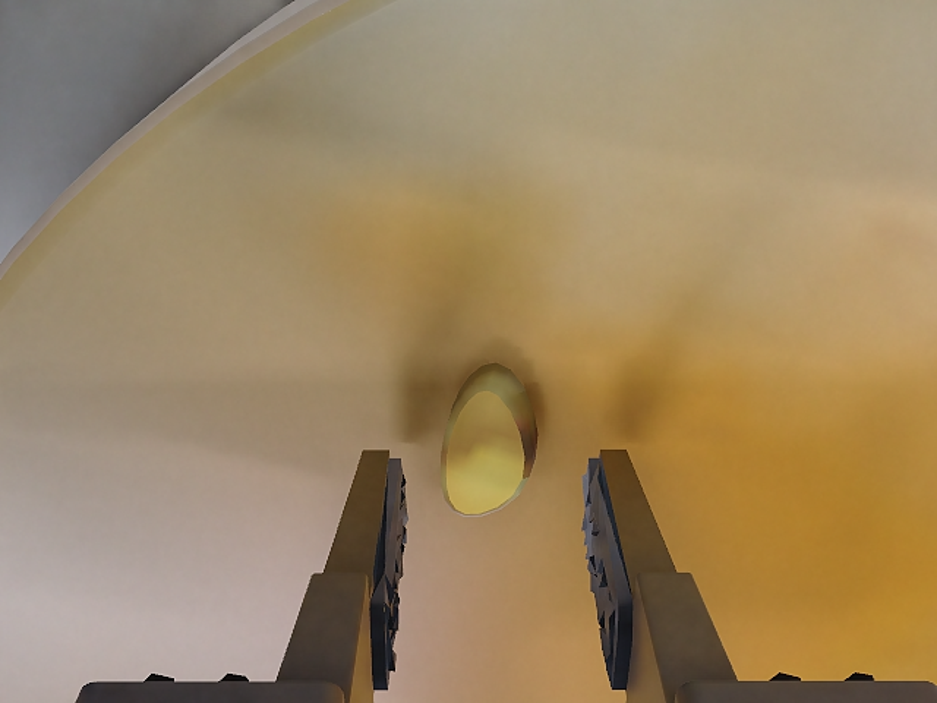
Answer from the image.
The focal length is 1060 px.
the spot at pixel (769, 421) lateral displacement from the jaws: 0.05 meters to the right.
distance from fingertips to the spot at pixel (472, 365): 0.02 meters.
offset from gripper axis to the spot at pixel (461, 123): 0.01 meters to the left, 0.06 meters up.
